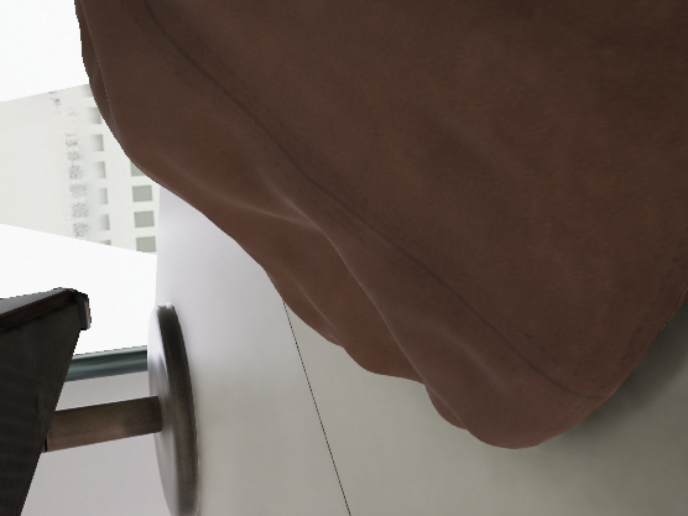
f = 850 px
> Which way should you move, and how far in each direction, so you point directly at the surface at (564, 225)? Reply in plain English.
To center the surface at (564, 225) on the tool axis, the gripper moves 0.014 meters to the right and 0.011 meters up.
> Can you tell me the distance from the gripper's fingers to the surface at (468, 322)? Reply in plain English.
The gap from the gripper tips to the surface at (468, 322) is around 0.021 meters.
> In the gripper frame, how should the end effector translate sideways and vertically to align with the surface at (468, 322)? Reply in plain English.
The sideways and vertical offset from the gripper's axis to the surface at (468, 322) is 0.004 meters to the right and 0.010 meters down.
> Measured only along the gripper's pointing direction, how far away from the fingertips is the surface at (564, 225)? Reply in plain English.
To be level with the surface at (564, 225), the gripper must still advance 0.007 meters.
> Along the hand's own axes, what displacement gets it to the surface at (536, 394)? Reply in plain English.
For the jaws to reach the surface at (536, 394), they need to travel 0.013 meters to the right, 0.018 meters down and 0.011 meters forward.
